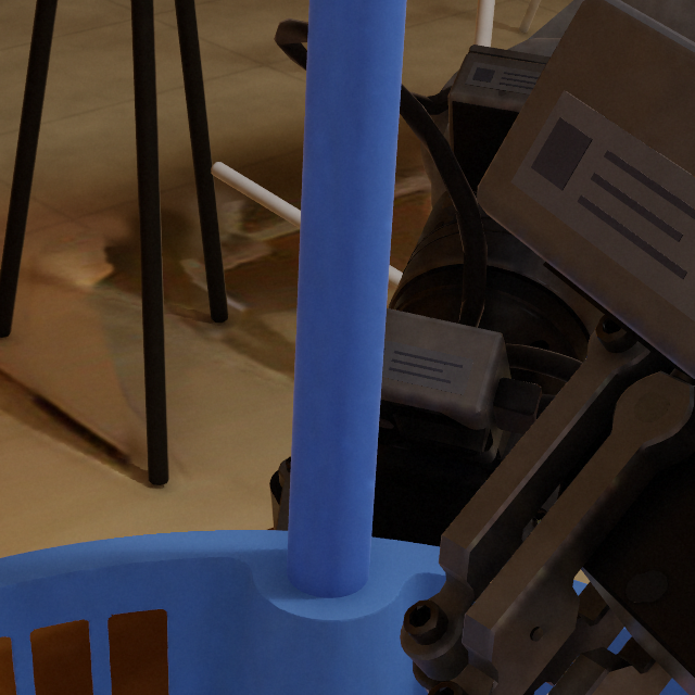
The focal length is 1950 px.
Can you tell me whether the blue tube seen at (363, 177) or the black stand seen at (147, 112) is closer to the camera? the blue tube
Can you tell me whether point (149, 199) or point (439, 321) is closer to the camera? point (439, 321)
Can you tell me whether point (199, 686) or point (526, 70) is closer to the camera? point (199, 686)
